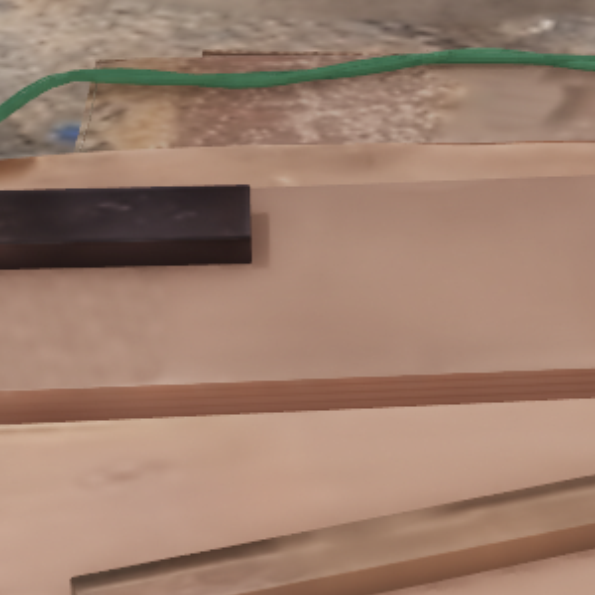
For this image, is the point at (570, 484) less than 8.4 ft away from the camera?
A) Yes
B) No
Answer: A
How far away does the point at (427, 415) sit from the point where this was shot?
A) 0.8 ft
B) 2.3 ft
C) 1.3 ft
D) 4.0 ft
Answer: D
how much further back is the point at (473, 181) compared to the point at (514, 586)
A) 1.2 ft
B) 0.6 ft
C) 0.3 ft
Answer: B
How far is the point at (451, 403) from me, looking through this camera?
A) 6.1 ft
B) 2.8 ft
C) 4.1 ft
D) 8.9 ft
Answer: C
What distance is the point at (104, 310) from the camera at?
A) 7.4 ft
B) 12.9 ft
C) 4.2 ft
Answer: C
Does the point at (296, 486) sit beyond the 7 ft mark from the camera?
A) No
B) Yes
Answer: A
